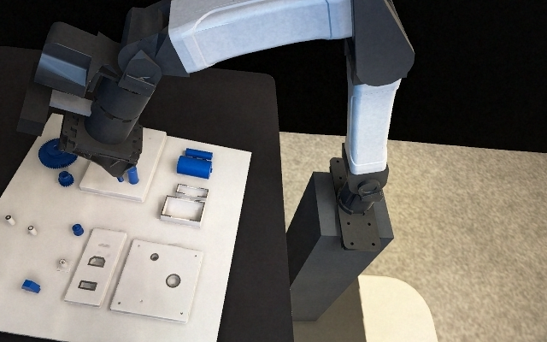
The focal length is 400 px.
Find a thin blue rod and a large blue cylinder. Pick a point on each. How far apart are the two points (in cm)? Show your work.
Thin blue rod: at (189, 152), depth ≈ 74.3 cm
Large blue cylinder: at (203, 166), depth ≈ 70.8 cm
Difference in the image plane ≈ 4.2 cm
Depth difference = 74.3 − 70.8 = 3.5 cm
Total distance = √(difference in the image plane² + depth difference²) = √(4.2² + 3.5²) = 5.5 cm
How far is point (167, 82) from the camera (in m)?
0.86
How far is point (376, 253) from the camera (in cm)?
79.5
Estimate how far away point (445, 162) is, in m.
2.07
